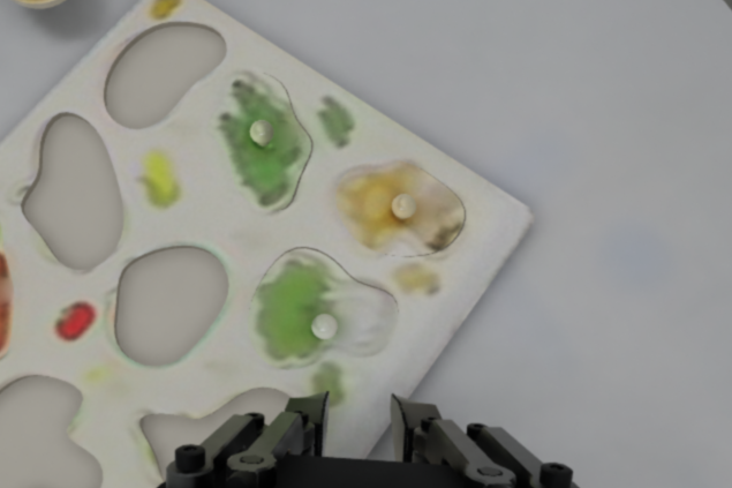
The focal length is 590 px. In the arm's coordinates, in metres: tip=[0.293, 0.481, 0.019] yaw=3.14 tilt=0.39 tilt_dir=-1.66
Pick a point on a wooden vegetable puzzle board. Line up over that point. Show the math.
Wooden vegetable puzzle board: pixel (106, 310)
Spot straight below the gripper: (355, 406)
Error right in the image ≈ -0.117 m
Error up in the image ≈ 0.039 m
Image right, in the arm's axes = (cos(yaw), sin(yaw)) = (cos(3.14), sin(3.14)) = (-1.000, 0.002)
Image up, in the arm's axes = (-sin(yaw), cos(yaw)) = (-0.002, -1.000)
Move = error right · image right + error up · image up = -0.117 · (-1.000, 0.002) + 0.039 · (-0.002, -1.000) = (0.117, -0.039) m
New position = tip + move = (0.293, 0.481) + (0.117, -0.039) = (0.410, 0.442) m
Length of the move = √(0.117² + (-0.039)²) = 0.123 m
Lined up to begin with (within 0.02 m)? 0.123 ≥ 0.02, so no
